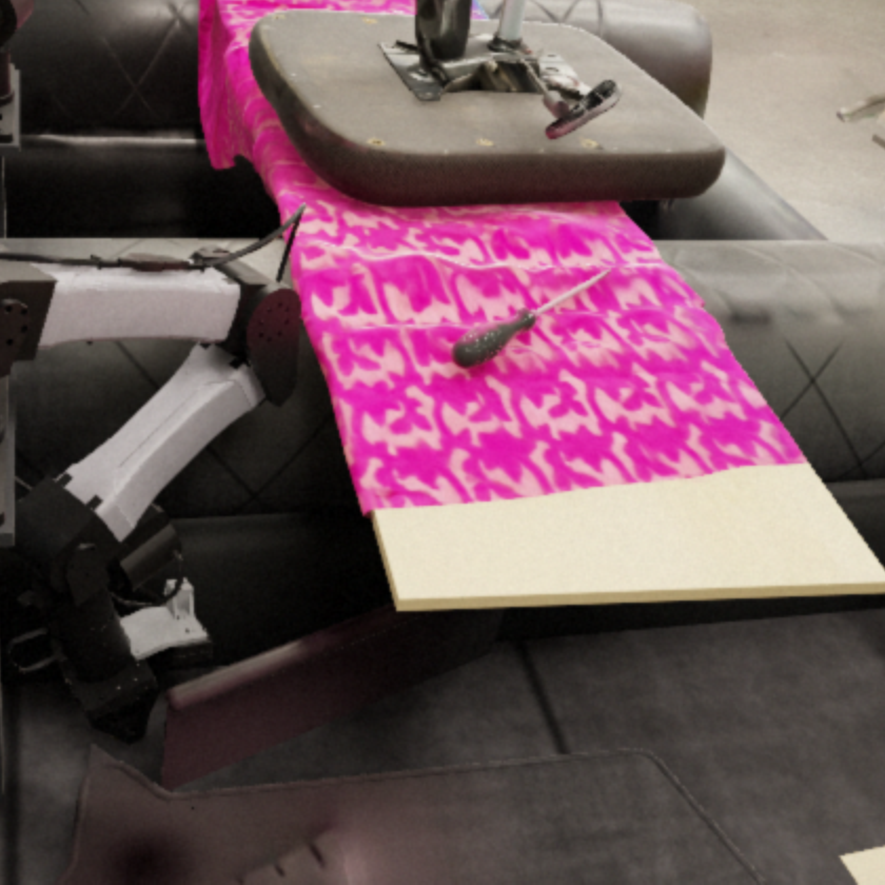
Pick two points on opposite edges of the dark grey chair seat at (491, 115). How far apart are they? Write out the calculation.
Real size: about 50.3 cm
Endpoints: (269, 104), (709, 127)
Size in the image = sqrt((709 - 269)^2 + (127 - 104)^2) = 441 px
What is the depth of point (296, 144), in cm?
145.8
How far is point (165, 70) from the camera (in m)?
2.010
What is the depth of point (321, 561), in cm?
134.4
